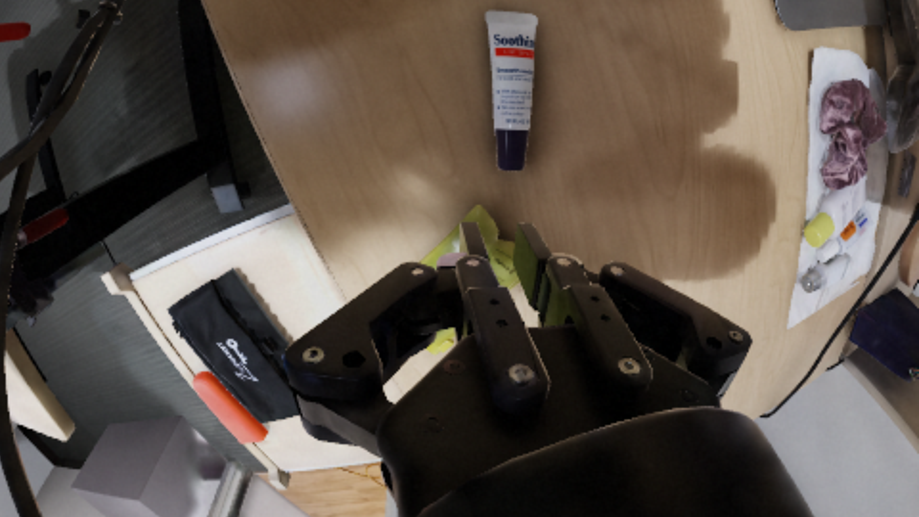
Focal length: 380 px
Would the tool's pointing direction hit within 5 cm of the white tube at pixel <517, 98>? no
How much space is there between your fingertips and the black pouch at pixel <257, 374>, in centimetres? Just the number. 30.0
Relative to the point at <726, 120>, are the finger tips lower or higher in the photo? lower
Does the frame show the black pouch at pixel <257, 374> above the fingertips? no
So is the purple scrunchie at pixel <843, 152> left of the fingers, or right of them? right
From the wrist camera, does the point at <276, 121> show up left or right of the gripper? left
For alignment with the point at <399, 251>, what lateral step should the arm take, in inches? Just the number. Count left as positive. 1.9
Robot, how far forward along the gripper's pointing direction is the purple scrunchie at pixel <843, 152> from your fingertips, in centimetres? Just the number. 2.6
